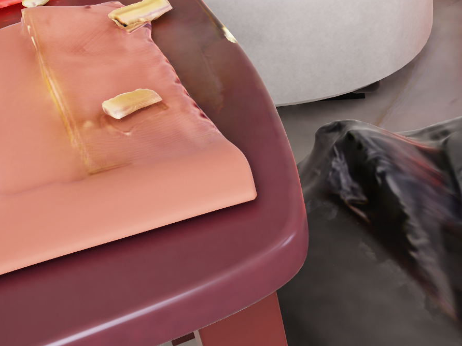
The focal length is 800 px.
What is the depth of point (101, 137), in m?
0.37
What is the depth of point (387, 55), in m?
1.10
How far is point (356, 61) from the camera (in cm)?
108.3
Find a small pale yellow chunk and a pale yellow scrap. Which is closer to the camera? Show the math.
Small pale yellow chunk: pixel (33, 1), depth: about 52.9 cm
Pale yellow scrap: pixel (145, 11), depth: about 47.6 cm
Depths: 47.6 < 52.9
Closer: pale yellow scrap
